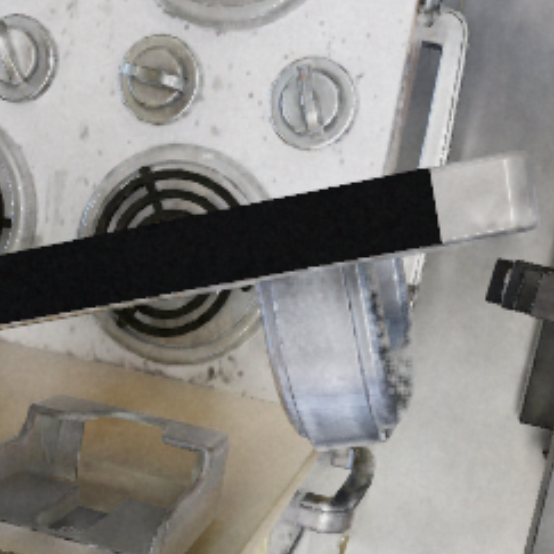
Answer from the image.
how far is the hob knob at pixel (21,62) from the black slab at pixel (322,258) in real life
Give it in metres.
From the black slab at pixel (322,258) to the hob knob at pixel (21,62) it is 0.48 m.
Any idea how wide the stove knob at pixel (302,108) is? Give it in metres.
The physical width of the stove knob at pixel (302,108) comes out to 0.03 m.
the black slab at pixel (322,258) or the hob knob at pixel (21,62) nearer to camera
When the black slab at pixel (322,258) and the hob knob at pixel (21,62) are compared by distance to the camera, the closer is the black slab.
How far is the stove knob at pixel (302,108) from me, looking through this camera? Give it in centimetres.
From where the picture was taken, the stove knob at pixel (302,108) is about 49 cm away.
